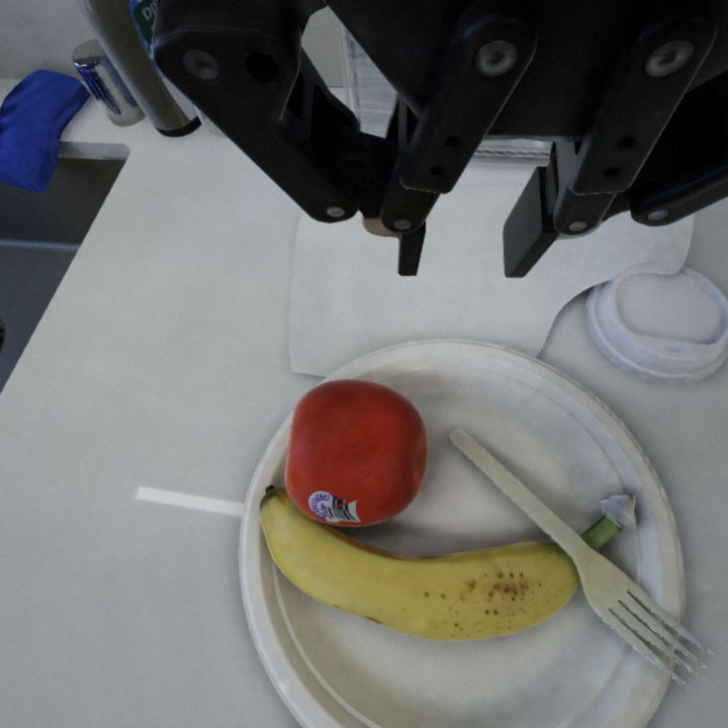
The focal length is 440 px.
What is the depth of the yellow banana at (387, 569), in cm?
21.5
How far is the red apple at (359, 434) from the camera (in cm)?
21.4
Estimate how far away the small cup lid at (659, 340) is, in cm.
29.9
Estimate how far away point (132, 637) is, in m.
0.238
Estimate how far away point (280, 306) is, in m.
0.323
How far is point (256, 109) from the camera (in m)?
0.081
